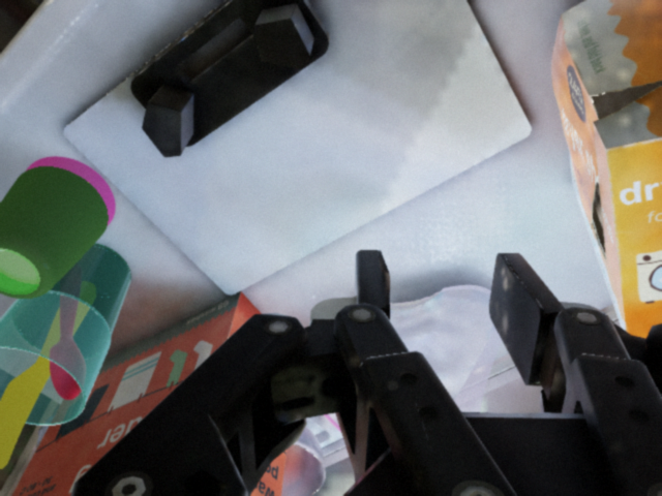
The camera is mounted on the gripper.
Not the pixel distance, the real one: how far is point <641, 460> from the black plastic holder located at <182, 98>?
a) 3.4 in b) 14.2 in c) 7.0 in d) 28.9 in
b
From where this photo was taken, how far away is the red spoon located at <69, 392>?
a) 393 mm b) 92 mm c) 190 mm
a
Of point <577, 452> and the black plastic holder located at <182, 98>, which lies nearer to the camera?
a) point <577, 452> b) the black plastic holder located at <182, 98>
a
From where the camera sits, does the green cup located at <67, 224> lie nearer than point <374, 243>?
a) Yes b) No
a
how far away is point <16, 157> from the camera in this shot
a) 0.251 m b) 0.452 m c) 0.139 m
b
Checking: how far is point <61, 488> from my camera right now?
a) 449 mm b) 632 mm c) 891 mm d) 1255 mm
a
